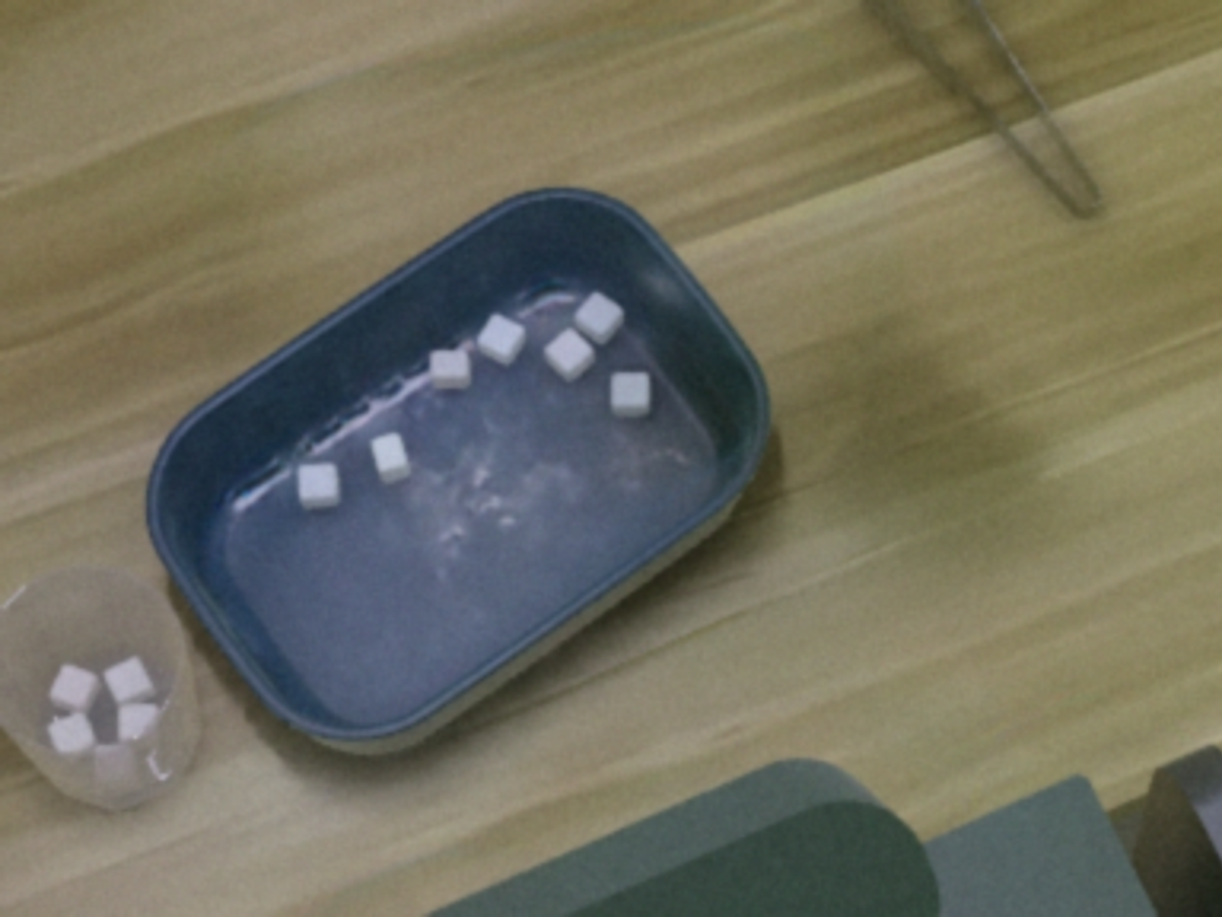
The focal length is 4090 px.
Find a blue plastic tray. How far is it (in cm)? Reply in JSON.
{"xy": [361, 660], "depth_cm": 169.8}
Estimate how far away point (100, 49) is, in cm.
180.9
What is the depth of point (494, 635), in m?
1.702
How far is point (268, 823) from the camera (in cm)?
167.5
